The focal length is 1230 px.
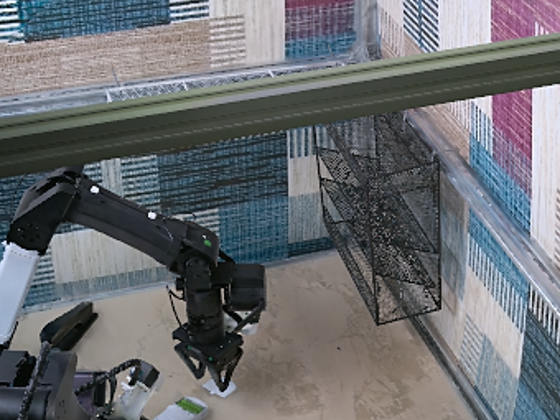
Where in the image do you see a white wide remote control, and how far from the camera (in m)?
[168, 419], 1.986 m

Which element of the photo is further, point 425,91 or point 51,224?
point 51,224

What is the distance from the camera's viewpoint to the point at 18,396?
4.883 ft

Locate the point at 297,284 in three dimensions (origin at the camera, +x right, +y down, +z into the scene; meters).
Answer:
(0.033, 0.140, 2.323)

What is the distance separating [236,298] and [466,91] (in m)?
1.05

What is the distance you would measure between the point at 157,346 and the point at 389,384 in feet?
1.37

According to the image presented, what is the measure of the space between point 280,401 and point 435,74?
123.4 cm

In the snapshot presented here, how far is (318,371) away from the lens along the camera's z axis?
2101 mm

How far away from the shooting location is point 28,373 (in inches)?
61.31

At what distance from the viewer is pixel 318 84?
86.4cm

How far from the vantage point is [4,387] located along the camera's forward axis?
1506mm

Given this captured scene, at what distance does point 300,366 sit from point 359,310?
191 mm

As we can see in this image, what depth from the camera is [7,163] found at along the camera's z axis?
823mm

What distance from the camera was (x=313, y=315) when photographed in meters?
2.24

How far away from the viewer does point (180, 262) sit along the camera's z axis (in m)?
1.86

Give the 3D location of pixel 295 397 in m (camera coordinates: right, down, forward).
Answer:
(0.026, 0.312, 2.045)

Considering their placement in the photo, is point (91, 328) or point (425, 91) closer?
point (425, 91)

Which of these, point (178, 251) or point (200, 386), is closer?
point (178, 251)
